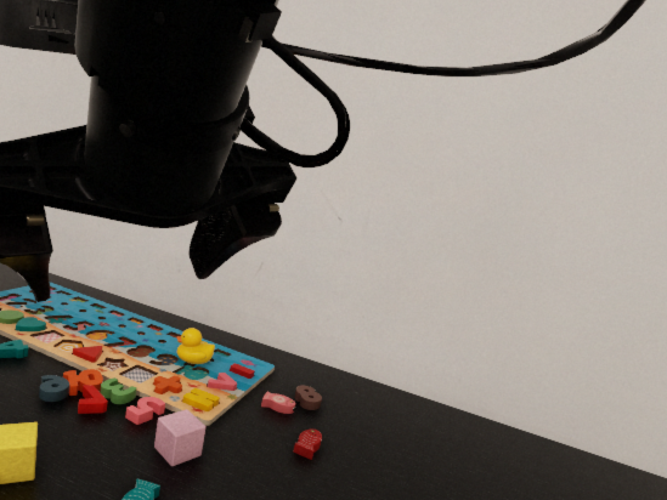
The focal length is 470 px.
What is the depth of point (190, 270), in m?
0.79
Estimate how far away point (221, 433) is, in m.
0.50
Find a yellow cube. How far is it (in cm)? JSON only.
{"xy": [7, 454], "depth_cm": 37.0}
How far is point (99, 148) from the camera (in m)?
0.17
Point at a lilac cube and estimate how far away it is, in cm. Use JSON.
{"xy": [185, 439], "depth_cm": 43.2}
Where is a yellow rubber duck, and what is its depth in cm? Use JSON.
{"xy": [192, 342], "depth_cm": 61.2}
